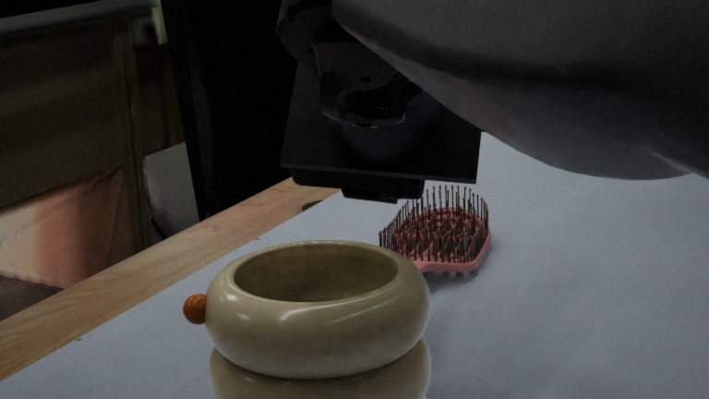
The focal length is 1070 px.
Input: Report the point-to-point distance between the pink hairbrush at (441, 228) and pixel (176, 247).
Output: 0.227 meters.
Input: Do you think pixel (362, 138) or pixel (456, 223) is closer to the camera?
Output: Pixel (362, 138).
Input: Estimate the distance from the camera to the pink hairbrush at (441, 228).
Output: 0.805 meters.
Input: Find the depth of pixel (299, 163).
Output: 0.556 meters.
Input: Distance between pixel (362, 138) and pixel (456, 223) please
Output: 0.261 meters.
